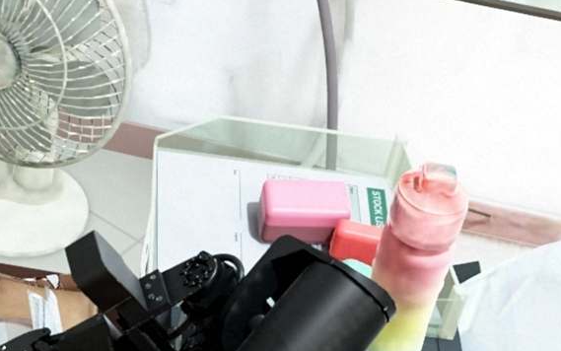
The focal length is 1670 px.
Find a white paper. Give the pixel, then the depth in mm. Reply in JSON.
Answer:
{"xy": [541, 305], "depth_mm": 1581}

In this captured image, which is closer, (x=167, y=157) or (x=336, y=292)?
(x=336, y=292)

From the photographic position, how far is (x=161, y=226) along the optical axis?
164.9cm

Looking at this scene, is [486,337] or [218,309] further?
[486,337]

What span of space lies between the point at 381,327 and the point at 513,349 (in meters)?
0.323

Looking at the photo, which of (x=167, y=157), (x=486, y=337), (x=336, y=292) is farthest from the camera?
(x=167, y=157)

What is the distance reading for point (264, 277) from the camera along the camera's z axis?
1.305 m

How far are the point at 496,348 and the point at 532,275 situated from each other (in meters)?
0.084

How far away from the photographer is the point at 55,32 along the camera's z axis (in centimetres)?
268.8

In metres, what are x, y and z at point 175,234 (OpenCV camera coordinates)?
(-0.104, 0.058, 1.644)

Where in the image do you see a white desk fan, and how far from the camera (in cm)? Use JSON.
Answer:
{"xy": [51, 64], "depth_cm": 271.1}

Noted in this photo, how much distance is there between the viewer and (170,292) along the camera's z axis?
4.276 feet

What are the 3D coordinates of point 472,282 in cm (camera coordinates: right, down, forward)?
(19.2, 10.7, 166.4)

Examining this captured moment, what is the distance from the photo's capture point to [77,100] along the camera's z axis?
279.4cm

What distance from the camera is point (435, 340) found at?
1612 millimetres

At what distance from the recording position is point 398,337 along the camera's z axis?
1459 mm

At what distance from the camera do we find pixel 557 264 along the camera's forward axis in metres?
1.609

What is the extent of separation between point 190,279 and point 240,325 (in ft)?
0.174

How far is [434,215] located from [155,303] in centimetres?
24.4
